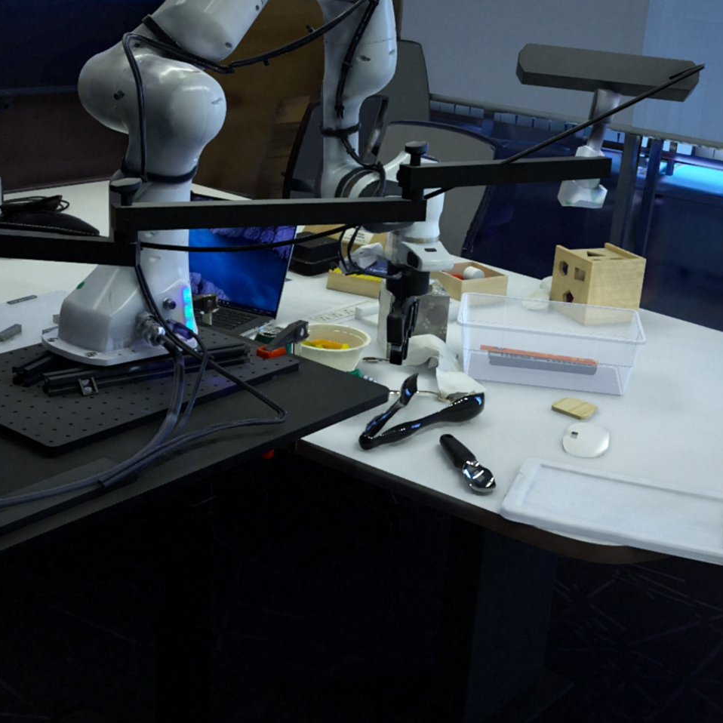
From the camera's viewpoint, the farther of the clear plastic bin at (549, 337) and the point at (118, 102) is the clear plastic bin at (549, 337).
Of the two, the point at (714, 365) and the point at (42, 322), the farther is the point at (714, 365).
From where the picture was taken, the point at (322, 532) is about 3.18 m away.
